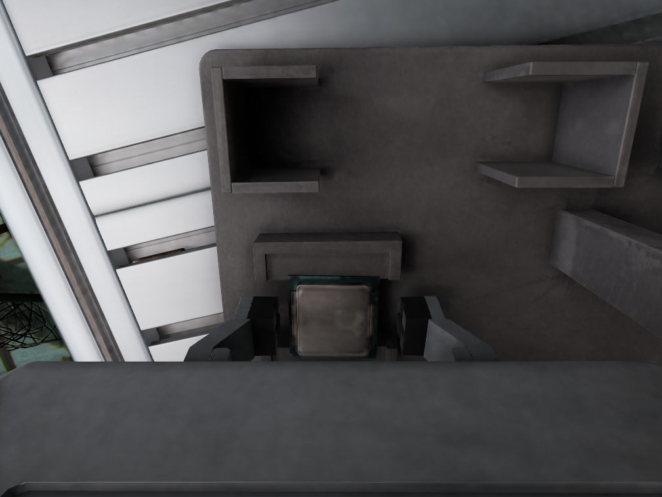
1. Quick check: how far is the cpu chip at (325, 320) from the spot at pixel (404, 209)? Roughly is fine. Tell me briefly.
It's about 2 inches.
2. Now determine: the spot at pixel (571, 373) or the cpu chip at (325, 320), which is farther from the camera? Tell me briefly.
The farther one is the cpu chip at (325, 320).
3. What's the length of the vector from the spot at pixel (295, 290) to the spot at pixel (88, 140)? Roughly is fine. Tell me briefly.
Roughly 4 inches in a straight line.
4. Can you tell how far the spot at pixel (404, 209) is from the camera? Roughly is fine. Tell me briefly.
7 inches, roughly.
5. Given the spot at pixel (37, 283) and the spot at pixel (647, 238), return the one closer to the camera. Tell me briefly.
The closer one is the spot at pixel (647, 238).
